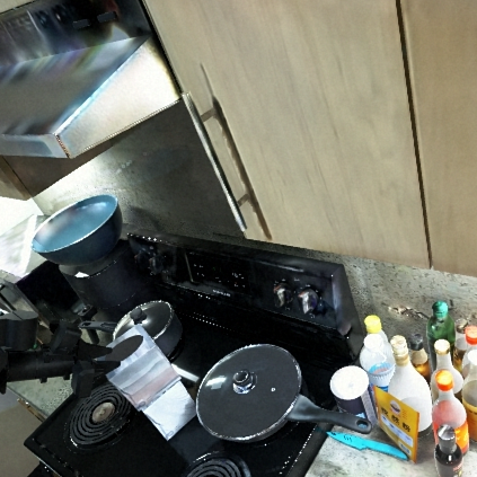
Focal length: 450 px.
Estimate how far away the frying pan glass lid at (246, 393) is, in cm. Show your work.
Physical span ≈ 26.3 cm
Endpoints: (208, 432), (288, 352)
Span in pixels = sqrt((288 - 208)^2 + (432 - 352)^2) = 113 px
Distance = focal length * physical span / span in pixels = 450 * 26.3 / 113 = 104.7 cm
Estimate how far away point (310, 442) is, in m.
1.021
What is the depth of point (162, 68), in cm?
56.2
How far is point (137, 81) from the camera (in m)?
0.554
